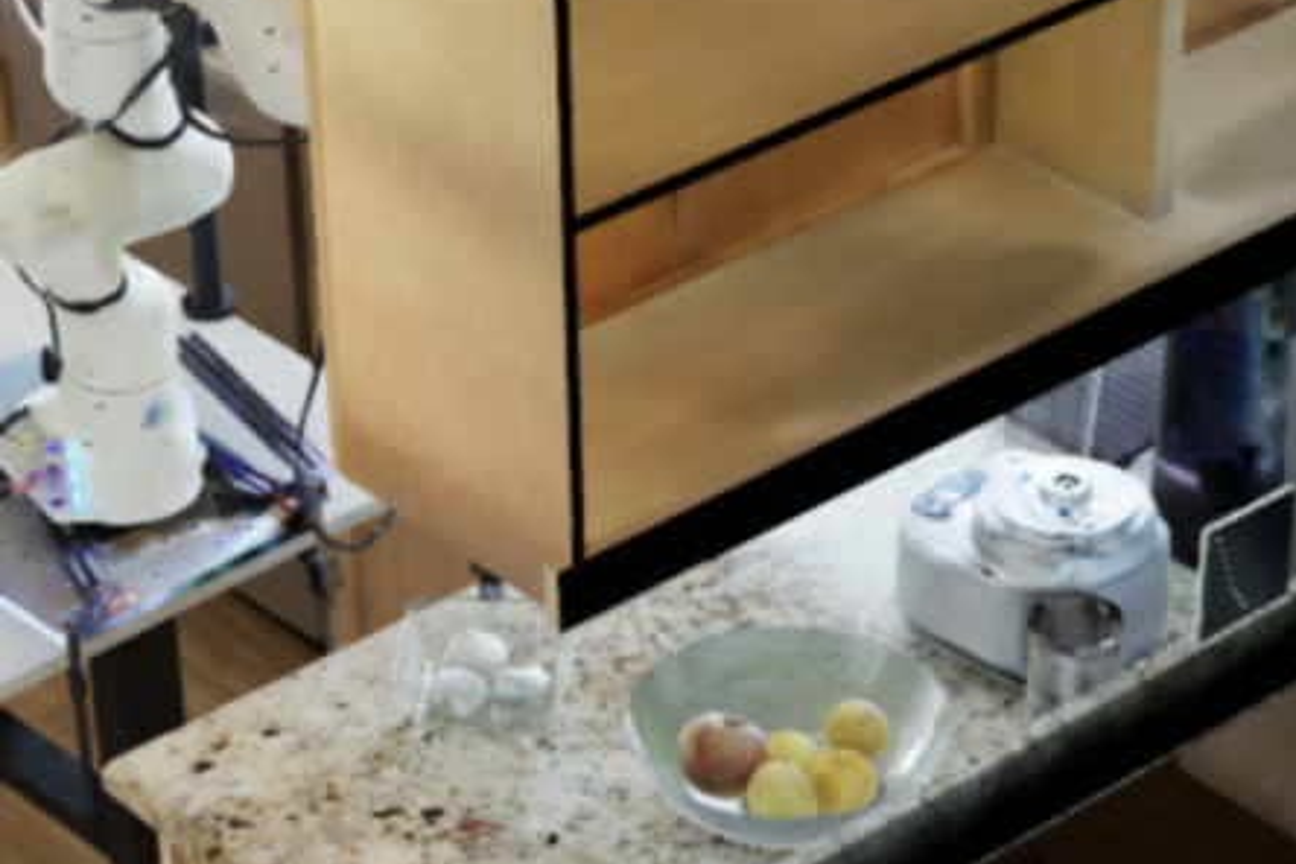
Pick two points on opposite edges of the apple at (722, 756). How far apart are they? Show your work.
Real span ~ 7.9 cm
Endpoints: (722, 715), (722, 799)
Span in the image = 799 - 715 = 84 px
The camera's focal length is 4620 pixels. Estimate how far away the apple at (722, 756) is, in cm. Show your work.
Depth = focal length * real span / span in the image = 4620 * 7.9 / 84 = 434.5 cm
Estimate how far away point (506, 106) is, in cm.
340.9
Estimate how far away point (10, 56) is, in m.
5.837
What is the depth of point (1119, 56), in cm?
400.8
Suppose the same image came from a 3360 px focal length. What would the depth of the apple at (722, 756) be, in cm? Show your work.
Depth = focal length * real span / span in the image = 3360 * 7.9 / 84 = 316.0 cm
